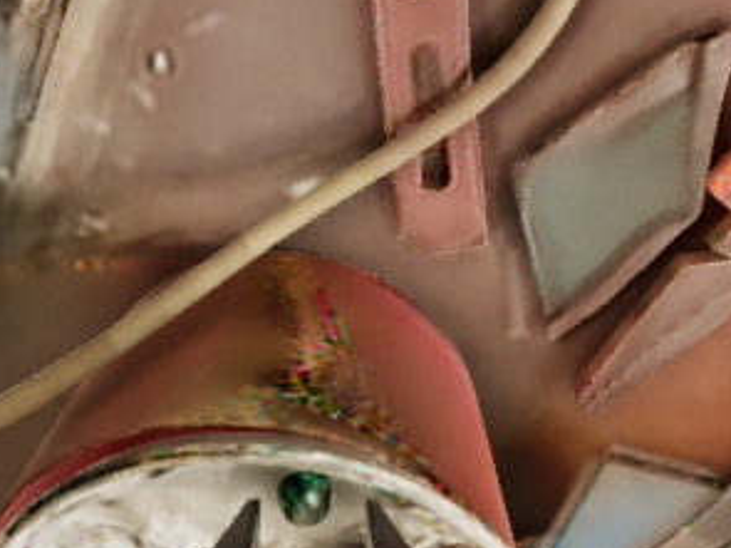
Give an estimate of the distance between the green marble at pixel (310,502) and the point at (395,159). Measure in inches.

3.5in

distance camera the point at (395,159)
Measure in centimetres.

21.8cm

